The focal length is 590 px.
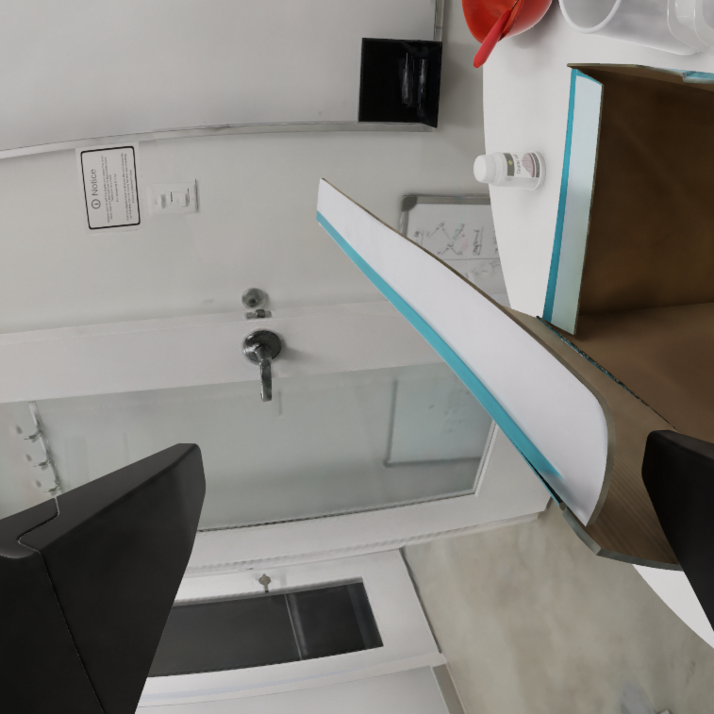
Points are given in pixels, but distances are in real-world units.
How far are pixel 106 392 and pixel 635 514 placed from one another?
1359 millimetres

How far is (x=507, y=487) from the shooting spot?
74.83 inches

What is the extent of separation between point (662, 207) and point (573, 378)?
30.4 centimetres

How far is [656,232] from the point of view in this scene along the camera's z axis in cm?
33.7

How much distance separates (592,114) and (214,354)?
1.142 meters

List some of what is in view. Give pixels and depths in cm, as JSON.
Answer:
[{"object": "white bottle", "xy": [522, 175], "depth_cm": 59.4}]

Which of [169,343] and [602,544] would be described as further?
[169,343]

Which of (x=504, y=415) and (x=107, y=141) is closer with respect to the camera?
(x=504, y=415)

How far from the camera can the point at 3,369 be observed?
47.00 inches

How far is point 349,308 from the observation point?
4.419 feet

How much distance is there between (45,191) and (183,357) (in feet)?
1.736

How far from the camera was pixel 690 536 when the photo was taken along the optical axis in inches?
3.48

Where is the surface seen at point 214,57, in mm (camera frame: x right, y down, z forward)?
(-318, -668, 1181)

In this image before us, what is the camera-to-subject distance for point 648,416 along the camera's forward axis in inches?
8.73

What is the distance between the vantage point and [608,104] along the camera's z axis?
0.291 m

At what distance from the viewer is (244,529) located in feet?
5.689

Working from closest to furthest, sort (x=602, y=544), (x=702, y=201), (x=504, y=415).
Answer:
(x=602, y=544), (x=504, y=415), (x=702, y=201)

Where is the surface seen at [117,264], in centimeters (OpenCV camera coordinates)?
(-59.4, -22.9, 137.7)
